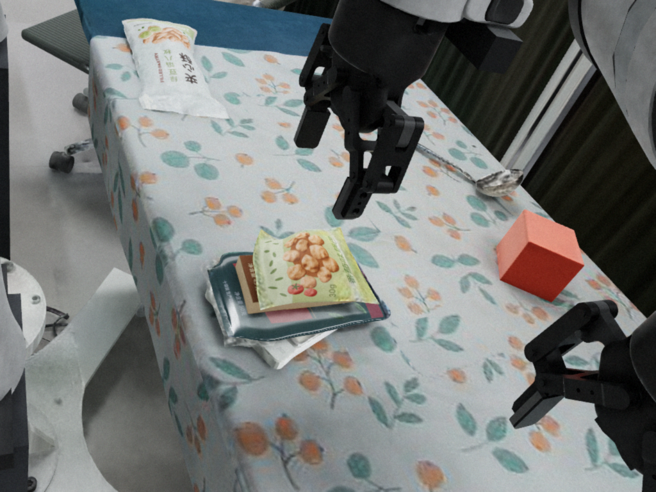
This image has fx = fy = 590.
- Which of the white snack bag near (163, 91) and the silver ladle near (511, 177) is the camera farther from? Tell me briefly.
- The silver ladle.
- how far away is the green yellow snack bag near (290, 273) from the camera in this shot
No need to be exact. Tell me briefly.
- That's 52 centimetres.
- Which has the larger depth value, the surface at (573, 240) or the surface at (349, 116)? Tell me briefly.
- the surface at (573, 240)
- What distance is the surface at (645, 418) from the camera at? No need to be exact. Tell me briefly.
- The camera is 31 centimetres from the surface at (645, 418).
